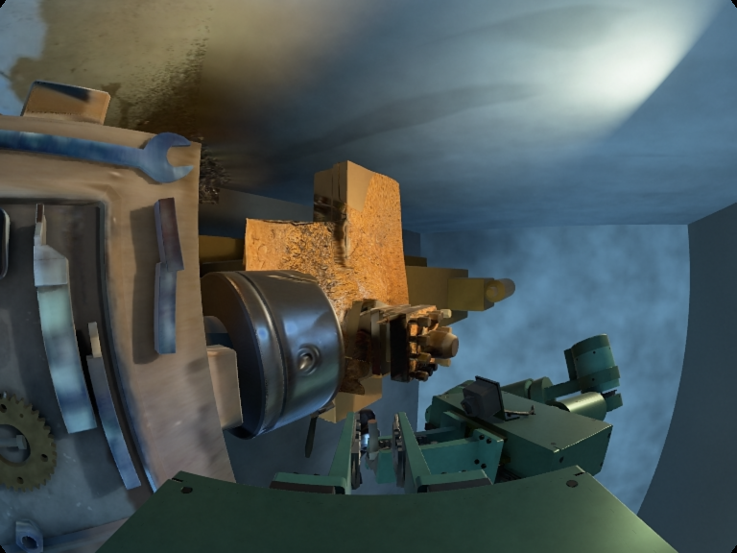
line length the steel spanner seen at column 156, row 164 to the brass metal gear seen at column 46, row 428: 217 mm.
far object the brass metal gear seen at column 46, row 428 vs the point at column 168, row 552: The brass metal gear seen at column 46, row 428.
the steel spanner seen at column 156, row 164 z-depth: 195 mm.
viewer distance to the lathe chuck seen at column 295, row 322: 367 mm.
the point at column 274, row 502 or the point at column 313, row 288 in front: The point at column 274, row 502.
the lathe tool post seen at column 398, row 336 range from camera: 676 mm.
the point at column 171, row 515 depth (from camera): 61 mm.
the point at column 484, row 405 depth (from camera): 205 mm.
